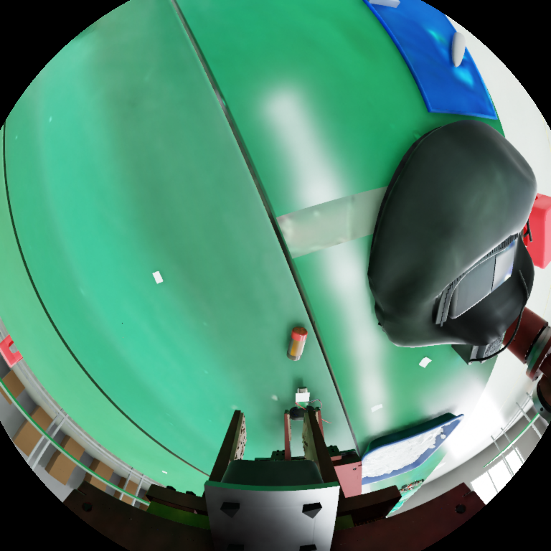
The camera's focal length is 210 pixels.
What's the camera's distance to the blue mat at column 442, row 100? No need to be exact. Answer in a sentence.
Measured from the camera, the blue mat at column 442, row 100 is 12 centimeters away.
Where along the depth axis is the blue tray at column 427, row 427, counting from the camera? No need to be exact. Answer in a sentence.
The distance between the lens and the blue tray at column 427, row 427 is 28 centimeters.
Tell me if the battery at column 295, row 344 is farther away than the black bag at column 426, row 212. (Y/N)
Y
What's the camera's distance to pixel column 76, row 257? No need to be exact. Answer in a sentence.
Along the camera's viewing axis, pixel column 76, row 257 is 19 centimeters out.
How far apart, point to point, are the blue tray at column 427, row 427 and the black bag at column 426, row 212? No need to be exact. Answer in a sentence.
The real-world distance between the blue tray at column 427, row 427 and the black bag at column 426, row 212 is approximately 43 centimeters.
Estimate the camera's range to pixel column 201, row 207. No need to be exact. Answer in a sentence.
Pixel column 201, row 207 has a depth from the camera of 17 centimeters.
